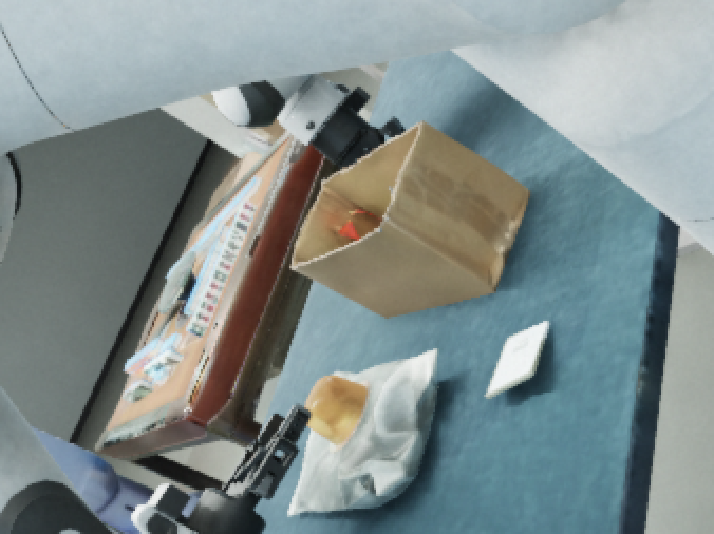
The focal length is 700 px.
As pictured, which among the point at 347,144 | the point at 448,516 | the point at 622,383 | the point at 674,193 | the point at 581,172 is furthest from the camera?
the point at 347,144

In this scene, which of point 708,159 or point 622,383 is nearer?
point 708,159

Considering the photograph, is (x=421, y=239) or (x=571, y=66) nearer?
(x=571, y=66)

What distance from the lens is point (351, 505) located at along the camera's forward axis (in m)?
0.724

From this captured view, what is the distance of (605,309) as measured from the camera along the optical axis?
0.631m

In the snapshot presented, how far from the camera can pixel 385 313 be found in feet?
3.108

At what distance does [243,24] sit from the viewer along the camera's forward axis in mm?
281

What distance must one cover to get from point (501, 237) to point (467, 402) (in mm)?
189

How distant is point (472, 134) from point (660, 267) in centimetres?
47.6

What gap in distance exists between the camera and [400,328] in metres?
0.918

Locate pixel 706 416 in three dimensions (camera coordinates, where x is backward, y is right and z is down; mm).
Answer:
(-1385, 657, 291)

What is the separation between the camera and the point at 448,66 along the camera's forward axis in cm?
126.4

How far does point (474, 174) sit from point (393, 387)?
244 millimetres

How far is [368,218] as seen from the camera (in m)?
0.981

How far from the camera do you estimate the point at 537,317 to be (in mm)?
700

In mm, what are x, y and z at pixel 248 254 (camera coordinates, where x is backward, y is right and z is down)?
(-1814, -284, -29)

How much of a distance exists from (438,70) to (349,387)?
72.3 centimetres
